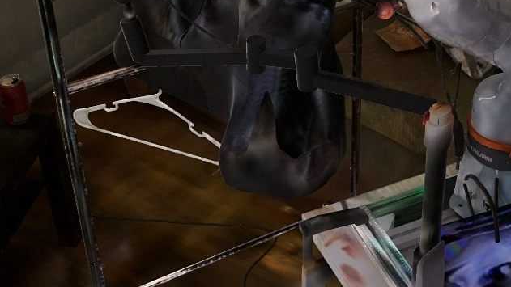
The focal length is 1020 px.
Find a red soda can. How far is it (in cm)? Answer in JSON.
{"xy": [15, 109], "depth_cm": 260.7}
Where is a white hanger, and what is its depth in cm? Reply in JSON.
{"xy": [83, 118], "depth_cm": 229.6}
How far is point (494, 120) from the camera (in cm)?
167.4
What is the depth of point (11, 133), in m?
2.61
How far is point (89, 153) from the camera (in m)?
3.25
